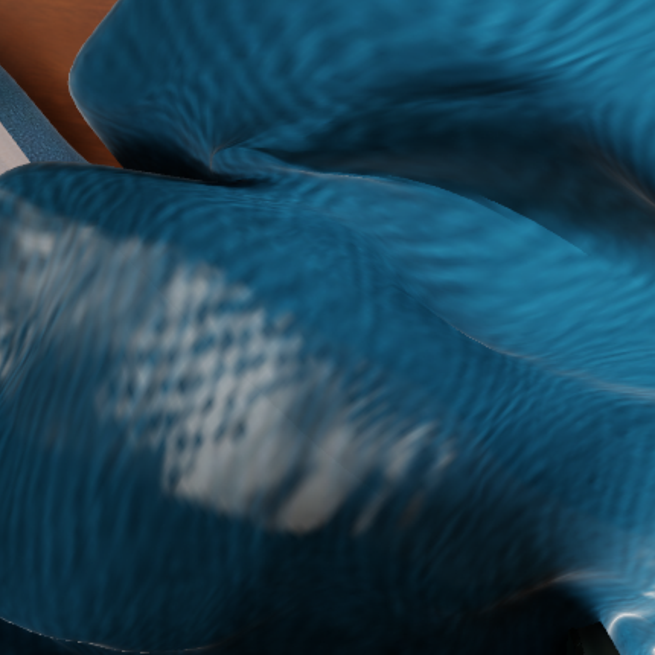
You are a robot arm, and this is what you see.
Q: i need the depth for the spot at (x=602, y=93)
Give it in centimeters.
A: 7.8 centimeters.
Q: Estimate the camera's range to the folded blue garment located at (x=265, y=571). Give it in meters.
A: 0.080 meters.
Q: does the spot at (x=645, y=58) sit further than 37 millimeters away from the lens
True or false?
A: True.
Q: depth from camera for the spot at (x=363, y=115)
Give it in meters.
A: 0.073 meters.
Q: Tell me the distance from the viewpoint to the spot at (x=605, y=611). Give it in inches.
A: 4.0 inches.
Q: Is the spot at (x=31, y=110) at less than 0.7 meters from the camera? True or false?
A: True.
